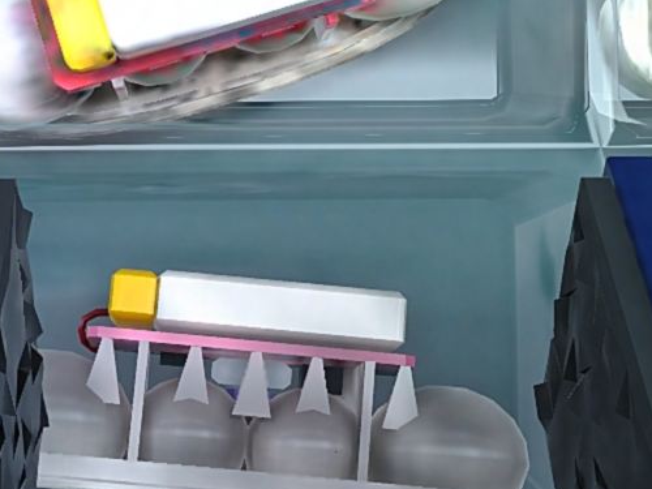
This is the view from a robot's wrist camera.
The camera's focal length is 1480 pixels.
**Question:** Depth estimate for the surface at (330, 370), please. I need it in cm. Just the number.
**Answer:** 16.3

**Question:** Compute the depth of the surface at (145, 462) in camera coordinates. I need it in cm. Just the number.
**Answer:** 14.7

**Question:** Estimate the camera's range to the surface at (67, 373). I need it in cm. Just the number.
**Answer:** 15.1

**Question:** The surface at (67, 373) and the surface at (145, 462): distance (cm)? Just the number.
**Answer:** 1.3

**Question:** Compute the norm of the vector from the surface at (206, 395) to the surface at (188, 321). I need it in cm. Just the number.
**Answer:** 0.8

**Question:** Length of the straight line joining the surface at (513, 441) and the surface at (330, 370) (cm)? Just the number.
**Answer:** 2.1

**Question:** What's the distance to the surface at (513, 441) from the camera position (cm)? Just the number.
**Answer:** 15.6

